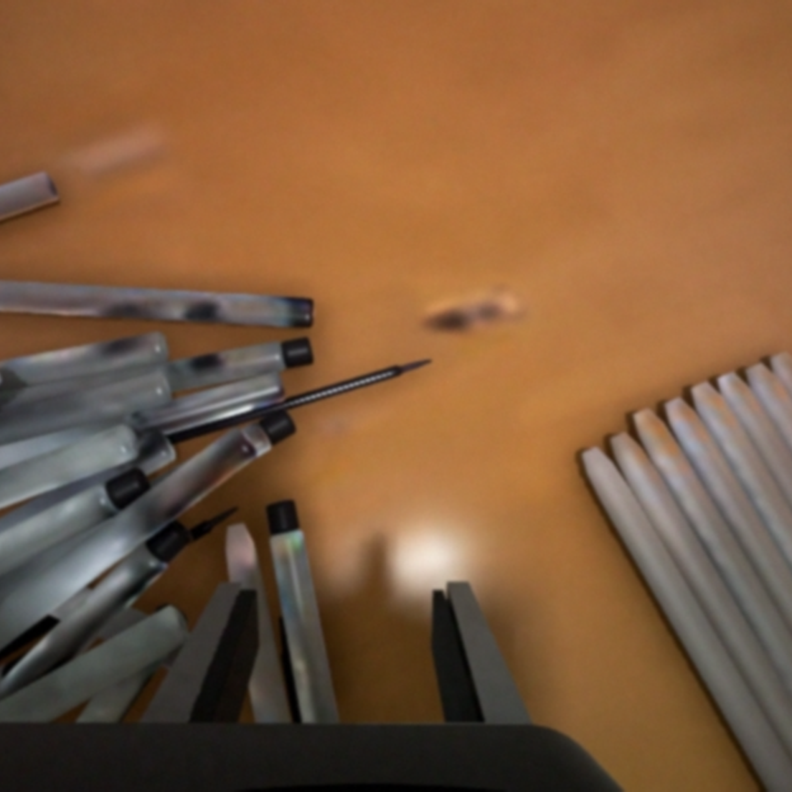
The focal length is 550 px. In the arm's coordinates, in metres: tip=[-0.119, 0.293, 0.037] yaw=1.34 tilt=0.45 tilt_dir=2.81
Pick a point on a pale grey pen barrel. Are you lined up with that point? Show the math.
Pale grey pen barrel: at (688, 617)
Going straight down, the gripper lands at: (341, 585)
Error right in the image ≈ 0.096 m
Error up in the image ≈ -0.007 m
Image right, in the arm's axes = (cos(yaw), sin(yaw)) = (cos(1.34), sin(1.34)) = (0.229, 0.973)
Image up, in the arm's axes = (-sin(yaw), cos(yaw)) = (-0.973, 0.229)
Move = error right · image right + error up · image up = 0.096 · (0.229, 0.973) + (-0.007) · (-0.973, 0.229) = (0.029, 0.092) m
Goal = tip + move = (-0.119, 0.293) + (0.029, 0.092) = (-0.090, 0.385) m
Distance to move = √(0.029² + 0.092²) = 0.096 m
Lined up (within 0.02 m)? 0.096 ≥ 0.02, so no
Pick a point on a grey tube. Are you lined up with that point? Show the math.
Grey tube: at (61, 413)
Going straight down, the gripper lands at: (341, 585)
Error right in the image ≈ -0.077 m
Error up in the image ≈ 0.047 m
Image right, in the arm's axes = (cos(yaw), sin(yaw)) = (cos(1.34), sin(1.34)) = (0.229, 0.973)
Image up, in the arm's axes = (-sin(yaw), cos(yaw)) = (-0.973, 0.229)
Move = error right · image right + error up · image up = -0.077 · (0.229, 0.973) + 0.047 · (-0.973, 0.229) = (-0.063, -0.064) m
Goal = tip + move = (-0.119, 0.293) + (-0.063, -0.064) = (-0.182, 0.229) m
Distance to move = √((-0.063)² + (-0.064)²) = 0.090 m
Lined up (within 0.02 m)? 0.090 ≥ 0.02, so no
